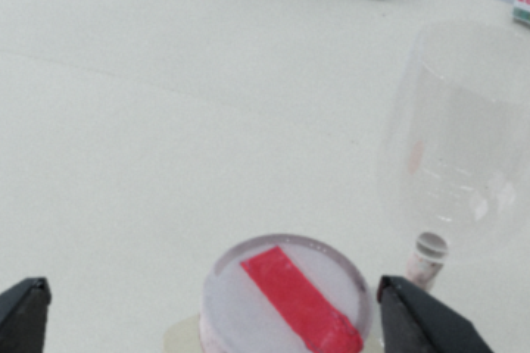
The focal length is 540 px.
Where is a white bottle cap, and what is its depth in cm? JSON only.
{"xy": [259, 321], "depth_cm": 11.2}
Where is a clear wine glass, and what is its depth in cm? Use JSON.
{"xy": [442, 184], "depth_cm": 16.6}
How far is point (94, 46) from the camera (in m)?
0.520
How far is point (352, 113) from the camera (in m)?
0.425
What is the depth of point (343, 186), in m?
0.370
